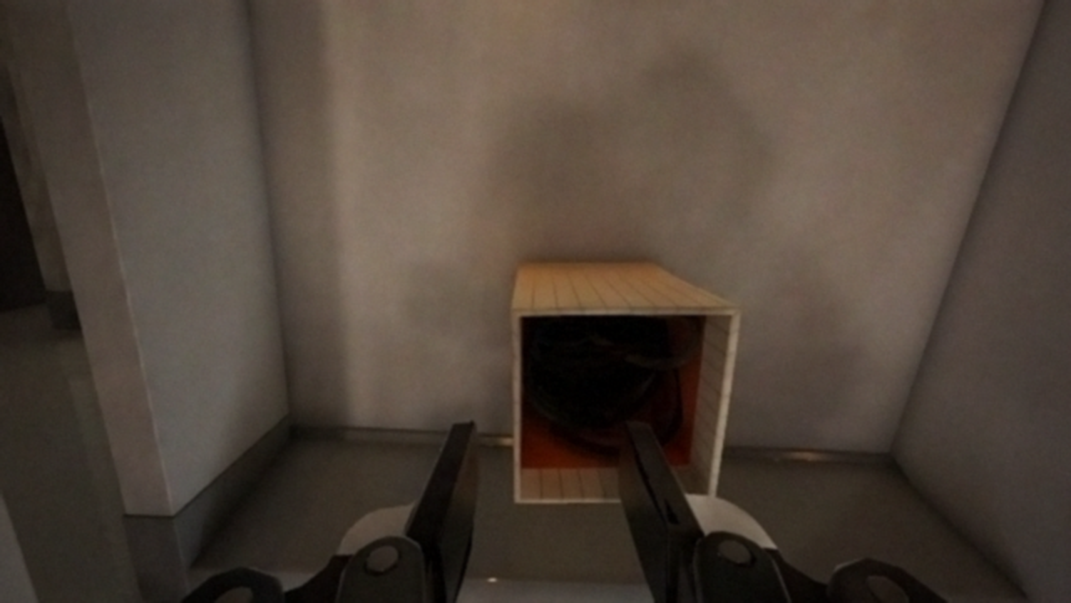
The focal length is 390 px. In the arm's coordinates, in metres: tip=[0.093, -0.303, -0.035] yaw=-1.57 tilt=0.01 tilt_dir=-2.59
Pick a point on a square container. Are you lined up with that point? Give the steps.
Square container: at (705, 382)
Where the gripper would land: (543, 366)
Offset right in the image ≈ 0.051 m
Offset up in the image ≈ 0.010 m (measured in the arm's xy plane; from this camera angle, the point appears below the landing spot)
Image right, in the arm's axes = (cos(yaw), sin(yaw)) = (cos(-1.57), sin(-1.57)) = (0.001, -1.000)
Image up, in the arm's axes = (-sin(yaw), cos(yaw)) = (1.000, 0.001)
Move = offset right × image right + offset up × image up = 0.051 × (0.001, -1.000) + 0.010 × (1.000, 0.001) = (0.010, -0.051) m
New position = tip + move = (0.093, -0.303) + (0.010, -0.051) = (0.103, -0.354) m
Length of the move = √(0.010² + (-0.051)²) = 0.052 m
Lined up (within 0.02 m)? 0.052 ≥ 0.02, so no
